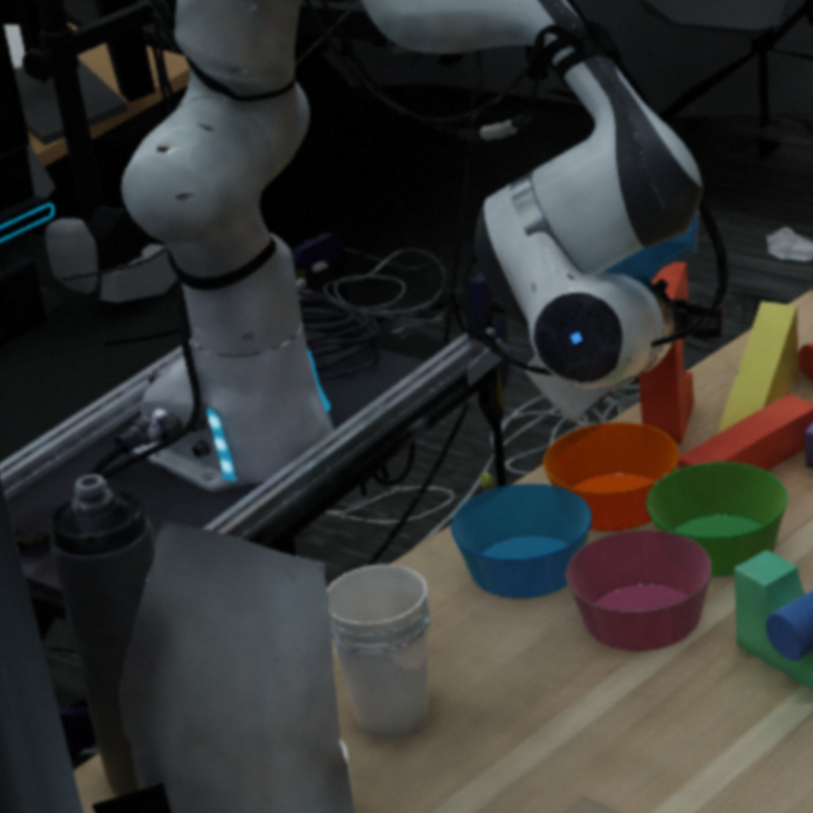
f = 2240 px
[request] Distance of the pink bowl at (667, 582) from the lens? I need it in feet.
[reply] roughly 6.1 feet
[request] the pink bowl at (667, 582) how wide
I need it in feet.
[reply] roughly 0.4 feet
